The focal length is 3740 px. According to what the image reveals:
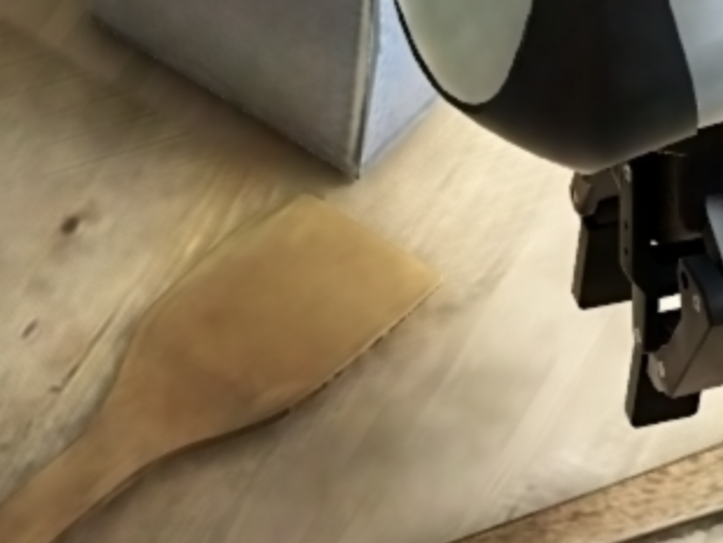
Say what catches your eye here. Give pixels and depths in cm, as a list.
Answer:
- wooden spatula (318, 301): 118.5 cm

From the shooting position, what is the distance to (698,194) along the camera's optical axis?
1027 mm

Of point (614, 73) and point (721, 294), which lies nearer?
point (614, 73)

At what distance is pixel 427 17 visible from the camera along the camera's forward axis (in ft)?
2.751

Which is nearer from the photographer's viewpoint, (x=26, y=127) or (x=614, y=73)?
(x=614, y=73)

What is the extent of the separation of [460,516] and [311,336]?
7.9 cm

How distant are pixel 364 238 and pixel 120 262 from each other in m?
0.079

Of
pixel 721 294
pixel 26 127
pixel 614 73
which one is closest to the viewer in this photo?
pixel 614 73

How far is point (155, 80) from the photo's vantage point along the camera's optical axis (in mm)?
1246

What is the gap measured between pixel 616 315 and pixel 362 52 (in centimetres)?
11.8

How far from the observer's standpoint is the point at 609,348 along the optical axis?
118.6 cm

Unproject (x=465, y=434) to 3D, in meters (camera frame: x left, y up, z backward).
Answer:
(-0.032, -0.051, -1.160)

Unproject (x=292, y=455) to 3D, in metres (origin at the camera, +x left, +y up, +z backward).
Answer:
(0.021, -0.057, -1.151)

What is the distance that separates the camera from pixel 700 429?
116.8cm

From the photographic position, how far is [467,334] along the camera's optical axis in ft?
3.891

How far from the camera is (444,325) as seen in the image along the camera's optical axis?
118.8 centimetres

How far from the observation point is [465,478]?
3.771 feet

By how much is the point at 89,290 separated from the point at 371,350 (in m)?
0.092
